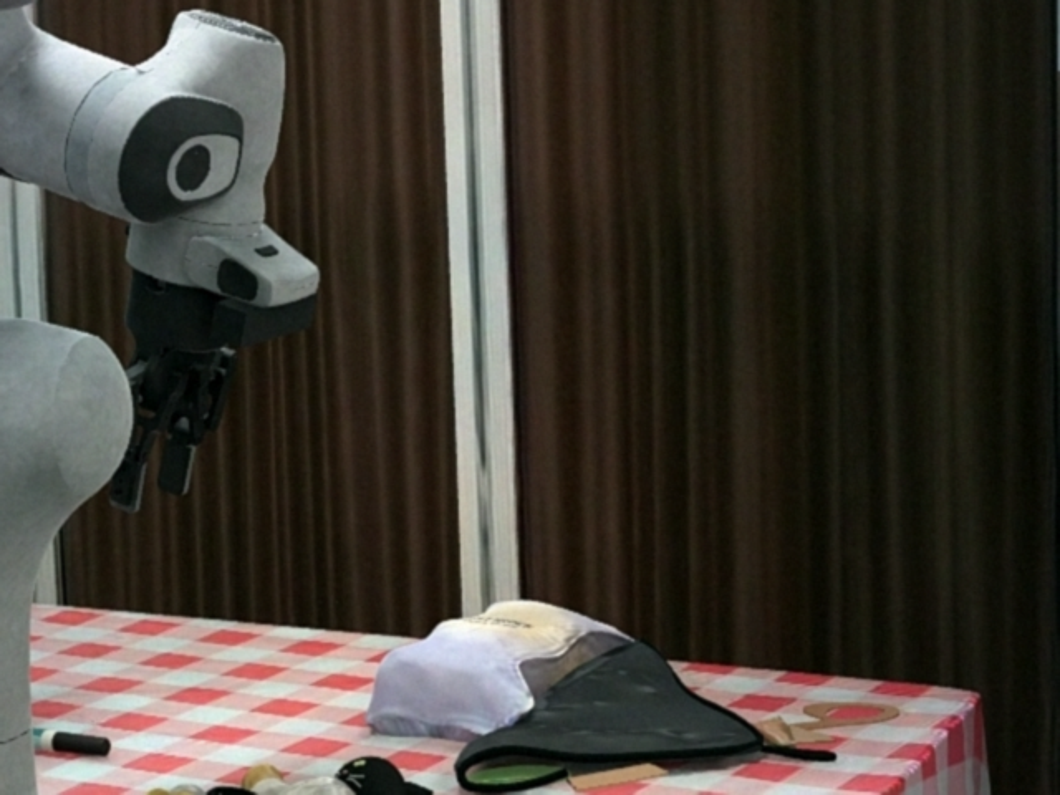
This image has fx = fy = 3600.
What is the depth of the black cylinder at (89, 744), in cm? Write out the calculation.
Physical size ≈ 4.6 cm
Edges: (51, 741), (110, 747)
Size in pixels = √((110 − 51)² + (747 − 741)²) = 59 px
Depth = focal length × physical size / size in pixels = 3600 × 4.6 / 59 = 280.7 cm
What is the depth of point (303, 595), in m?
3.33
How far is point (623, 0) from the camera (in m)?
3.05
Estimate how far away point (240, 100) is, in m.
2.39
